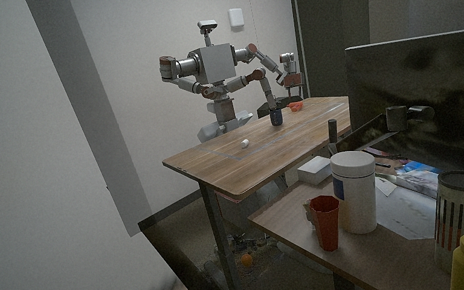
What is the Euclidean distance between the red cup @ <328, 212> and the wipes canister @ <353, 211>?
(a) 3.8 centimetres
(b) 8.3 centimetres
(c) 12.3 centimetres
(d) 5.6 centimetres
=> c
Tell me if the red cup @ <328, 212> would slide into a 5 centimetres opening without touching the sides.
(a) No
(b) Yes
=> a
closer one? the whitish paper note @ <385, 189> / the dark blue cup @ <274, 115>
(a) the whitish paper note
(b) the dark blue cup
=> a
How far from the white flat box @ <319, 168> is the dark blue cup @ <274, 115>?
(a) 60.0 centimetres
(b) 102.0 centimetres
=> a
